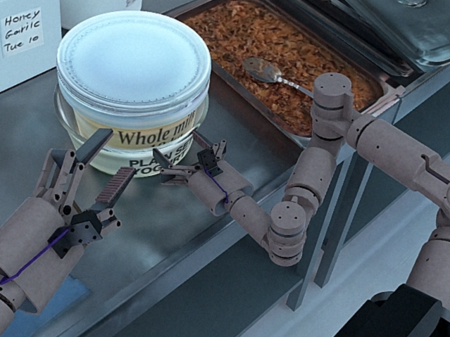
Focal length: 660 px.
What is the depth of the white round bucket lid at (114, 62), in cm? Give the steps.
Actual size ≈ 28.2 cm
Opposite edges: (56, 62), (211, 62)
Size in pixels = 211 − 56 = 155 px
Depth = focal length × actual size / size in pixels = 660 × 28.2 / 155 = 120.1 cm
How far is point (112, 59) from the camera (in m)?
1.242
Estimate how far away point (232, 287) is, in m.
2.005
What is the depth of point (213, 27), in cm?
162.7
